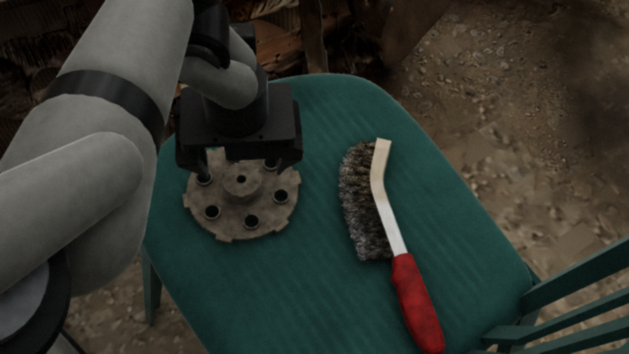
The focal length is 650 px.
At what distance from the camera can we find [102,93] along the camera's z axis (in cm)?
30.8

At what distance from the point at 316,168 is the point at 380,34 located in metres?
0.57

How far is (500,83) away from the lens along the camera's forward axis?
131.4 cm

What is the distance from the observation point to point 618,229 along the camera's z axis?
115.6 centimetres

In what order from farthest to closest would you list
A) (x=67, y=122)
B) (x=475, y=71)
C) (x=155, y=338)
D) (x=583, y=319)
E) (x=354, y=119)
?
1. (x=475, y=71)
2. (x=155, y=338)
3. (x=354, y=119)
4. (x=583, y=319)
5. (x=67, y=122)

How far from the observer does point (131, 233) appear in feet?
0.93

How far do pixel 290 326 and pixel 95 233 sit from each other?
0.39 m

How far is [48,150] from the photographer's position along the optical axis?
0.27m

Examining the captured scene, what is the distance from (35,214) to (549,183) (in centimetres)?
111.6

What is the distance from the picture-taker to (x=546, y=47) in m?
1.37

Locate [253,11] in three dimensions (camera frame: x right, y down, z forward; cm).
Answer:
(-10.1, -27.3, 107.3)

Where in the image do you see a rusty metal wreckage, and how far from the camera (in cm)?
(314, 46), 103.5 cm

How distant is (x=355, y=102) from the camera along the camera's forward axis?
30.57 inches

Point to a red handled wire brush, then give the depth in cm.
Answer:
(362,169), 71.4 cm

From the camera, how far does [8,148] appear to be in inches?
11.31

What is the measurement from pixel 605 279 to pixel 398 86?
0.52 m

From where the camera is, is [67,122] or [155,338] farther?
[155,338]

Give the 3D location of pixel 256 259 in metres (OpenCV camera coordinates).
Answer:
(-0.060, 0.085, 0.668)

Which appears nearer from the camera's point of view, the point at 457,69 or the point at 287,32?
the point at 287,32
